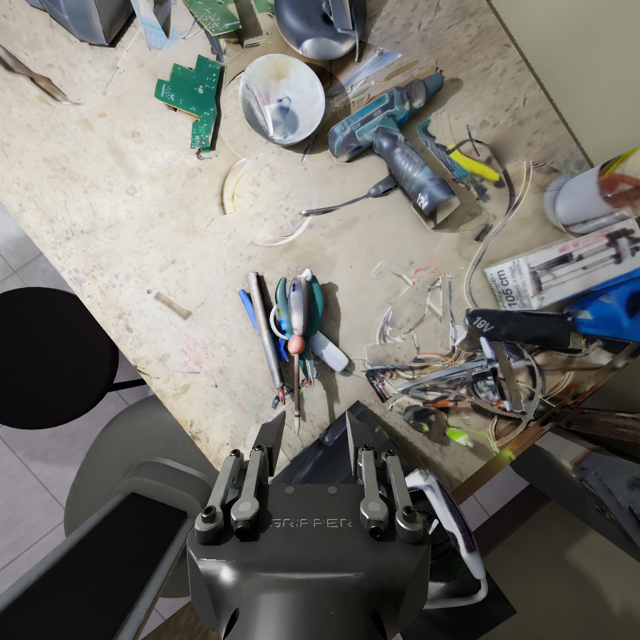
Find the distance between the white bowl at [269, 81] and the camera. Answer in metres. Round it. About 0.35 m
Given the gripper's current pointing direction, how far ahead of the fingertips is the cordless drill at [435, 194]? Answer in metres. Round it. About 0.16 m
how much further forward from the fingertips to the spot at [432, 390]
Answer in metres. Round it. About 0.18 m
